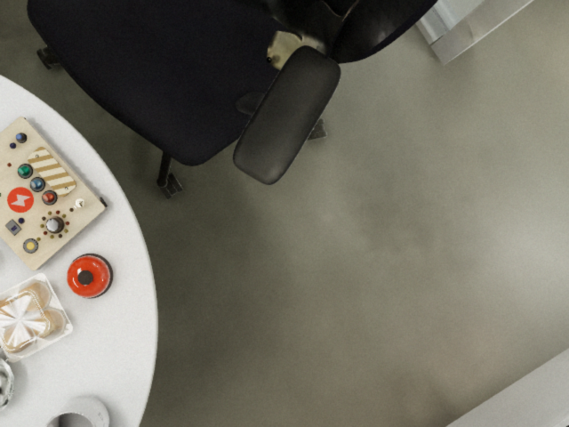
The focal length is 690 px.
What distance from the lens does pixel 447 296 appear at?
6.263ft

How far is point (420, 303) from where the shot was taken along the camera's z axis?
1.901m

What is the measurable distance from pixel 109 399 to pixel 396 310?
98.4cm

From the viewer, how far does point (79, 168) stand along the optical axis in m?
1.110

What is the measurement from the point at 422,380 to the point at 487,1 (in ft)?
3.274

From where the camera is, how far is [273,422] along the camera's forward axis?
185.7 cm

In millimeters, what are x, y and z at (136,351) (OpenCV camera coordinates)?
(-237, 222, 1111)

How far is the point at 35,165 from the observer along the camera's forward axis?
42.19 inches

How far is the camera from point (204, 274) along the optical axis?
6.066 ft

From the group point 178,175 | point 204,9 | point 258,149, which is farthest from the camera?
point 178,175

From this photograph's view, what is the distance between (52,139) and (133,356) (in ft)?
1.217

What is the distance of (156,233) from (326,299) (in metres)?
0.489

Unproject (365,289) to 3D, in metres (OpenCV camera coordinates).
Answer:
(0.222, 0.207, 1.888)

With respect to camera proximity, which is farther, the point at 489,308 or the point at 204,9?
the point at 489,308

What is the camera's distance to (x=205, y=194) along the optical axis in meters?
1.854

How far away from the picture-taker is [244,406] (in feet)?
6.072

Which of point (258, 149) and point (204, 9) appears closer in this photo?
point (258, 149)
